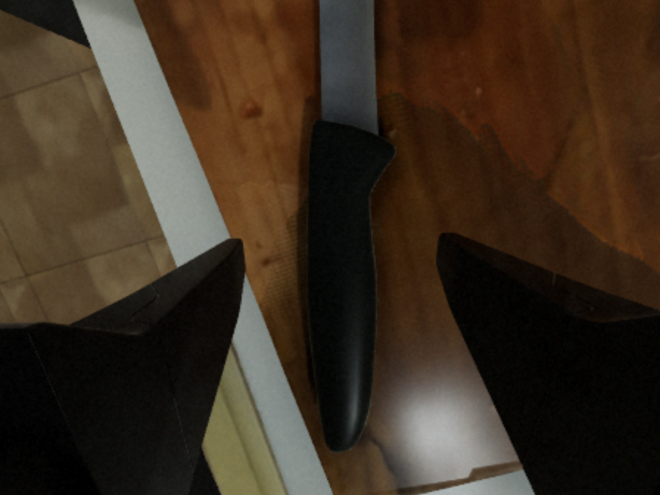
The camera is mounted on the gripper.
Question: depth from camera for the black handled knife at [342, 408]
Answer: Around 162 millimetres

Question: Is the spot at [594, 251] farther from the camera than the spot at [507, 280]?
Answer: Yep

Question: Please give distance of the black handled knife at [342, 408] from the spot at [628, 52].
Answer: Around 176 millimetres

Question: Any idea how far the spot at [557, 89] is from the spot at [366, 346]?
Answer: Around 124 millimetres

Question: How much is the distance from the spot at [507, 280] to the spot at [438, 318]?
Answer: Around 99 millimetres

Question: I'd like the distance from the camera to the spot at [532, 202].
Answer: Around 162 millimetres

